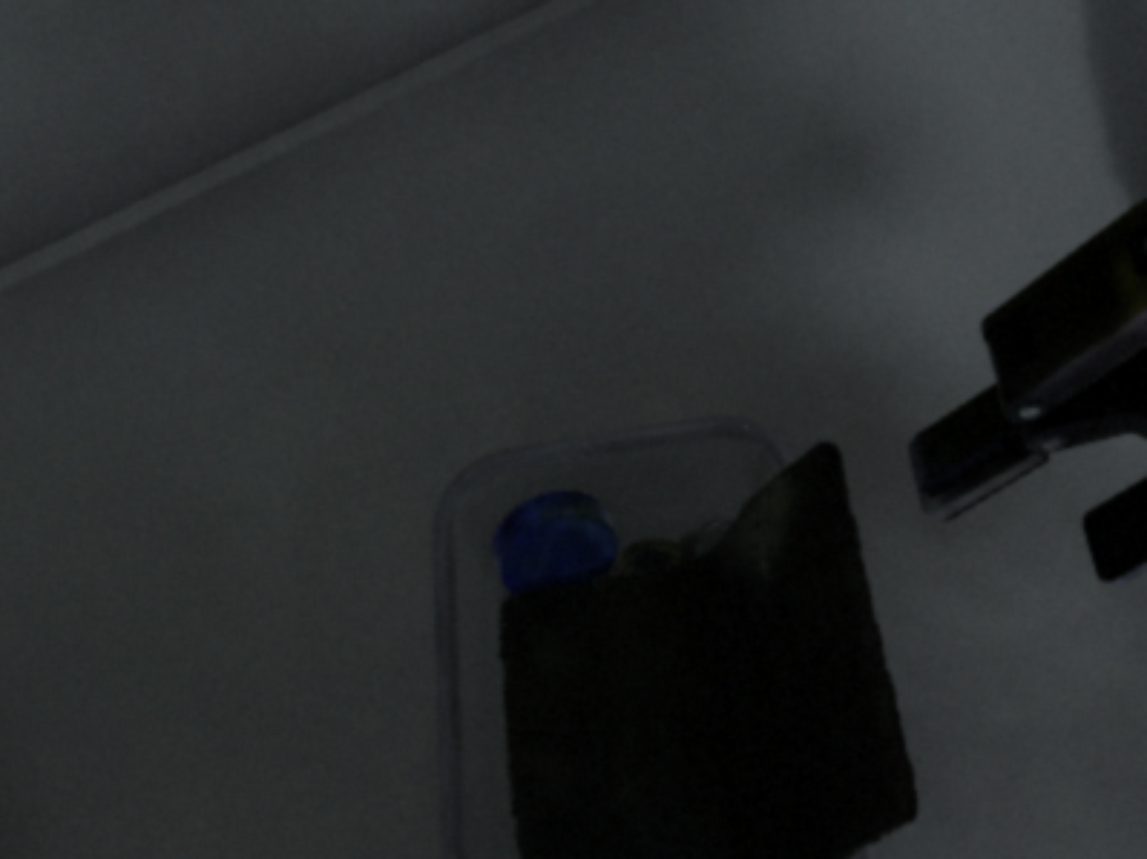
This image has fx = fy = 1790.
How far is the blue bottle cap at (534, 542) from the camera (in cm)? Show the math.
Actual size ≈ 4.0 cm
Opposite edges: (492, 550), (614, 528)
Apparent size = √((614 - 492)² + (550 - 528)²) = 124 px
Depth = focal length · actual size / apparent size = 1790 · 4.0 / 124 = 57.7 cm
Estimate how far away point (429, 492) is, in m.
0.629
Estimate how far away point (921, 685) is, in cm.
57.4
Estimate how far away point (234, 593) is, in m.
0.609
